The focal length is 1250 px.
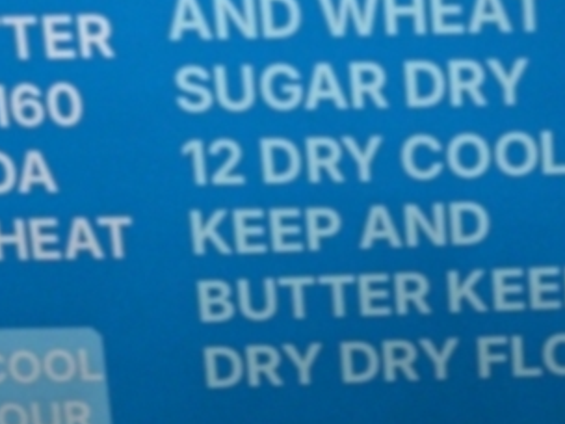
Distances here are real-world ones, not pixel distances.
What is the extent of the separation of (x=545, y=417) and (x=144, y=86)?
0.04 meters

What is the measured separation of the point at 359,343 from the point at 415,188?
1.4cm

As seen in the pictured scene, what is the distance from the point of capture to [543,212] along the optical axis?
0.10 meters

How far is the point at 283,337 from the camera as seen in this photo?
0.10 meters

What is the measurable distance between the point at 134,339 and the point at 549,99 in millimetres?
39

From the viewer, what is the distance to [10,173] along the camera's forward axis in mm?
101

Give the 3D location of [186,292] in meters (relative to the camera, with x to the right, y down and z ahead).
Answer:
(-0.008, 0.007, 0.104)

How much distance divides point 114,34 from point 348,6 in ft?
0.06

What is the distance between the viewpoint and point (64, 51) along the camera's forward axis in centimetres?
9.9

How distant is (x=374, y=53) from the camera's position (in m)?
0.10

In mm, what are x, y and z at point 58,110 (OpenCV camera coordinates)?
(-18, -8, 100)

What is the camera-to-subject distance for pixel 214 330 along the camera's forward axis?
0.10 meters

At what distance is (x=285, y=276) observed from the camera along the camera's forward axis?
104 mm

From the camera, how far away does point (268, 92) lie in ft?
0.33

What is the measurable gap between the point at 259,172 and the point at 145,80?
12mm

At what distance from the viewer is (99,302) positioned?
10.4 centimetres

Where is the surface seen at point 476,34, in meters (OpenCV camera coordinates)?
(0.015, -0.014, 0.101)
